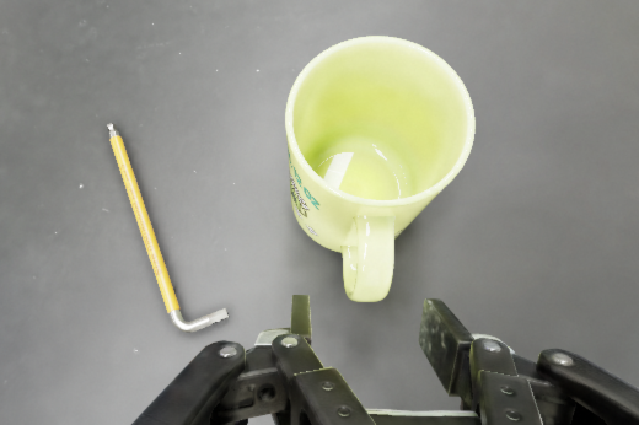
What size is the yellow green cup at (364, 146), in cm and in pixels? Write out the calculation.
True span ~ 11.6 cm
Edges: (311, 238), (423, 48)
Apparent span = sqrt((423 - 311)**2 + (238 - 48)**2) = 221 px
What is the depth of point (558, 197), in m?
0.272
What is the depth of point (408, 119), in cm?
23.1
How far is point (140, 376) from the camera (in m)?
0.246
